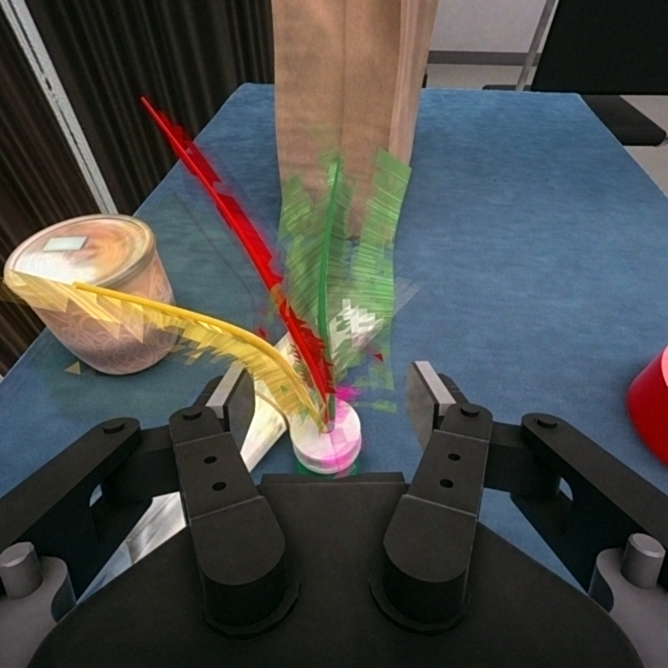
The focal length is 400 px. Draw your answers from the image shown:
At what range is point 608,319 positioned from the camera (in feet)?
1.059

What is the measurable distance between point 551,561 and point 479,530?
0.183 metres

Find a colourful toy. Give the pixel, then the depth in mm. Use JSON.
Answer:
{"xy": [214, 252], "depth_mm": 94}

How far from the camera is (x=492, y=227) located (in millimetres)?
411

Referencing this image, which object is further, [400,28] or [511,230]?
[511,230]

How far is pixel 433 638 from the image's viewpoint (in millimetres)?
53

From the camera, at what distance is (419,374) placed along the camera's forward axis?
0.137 metres

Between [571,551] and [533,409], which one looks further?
[533,409]

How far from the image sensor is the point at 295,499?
3.08 inches

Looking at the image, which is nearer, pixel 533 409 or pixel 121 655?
pixel 121 655

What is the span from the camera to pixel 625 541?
73 mm

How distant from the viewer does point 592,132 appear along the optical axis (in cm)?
57.0

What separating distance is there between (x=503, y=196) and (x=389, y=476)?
45.2cm

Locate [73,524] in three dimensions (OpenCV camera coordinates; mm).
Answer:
(-53, 39, 81)

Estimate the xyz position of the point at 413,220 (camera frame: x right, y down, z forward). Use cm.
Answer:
(8.5, -12.1, 42.1)

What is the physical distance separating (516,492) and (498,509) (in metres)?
0.140

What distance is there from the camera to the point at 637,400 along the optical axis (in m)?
0.258

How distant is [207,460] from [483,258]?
0.355m
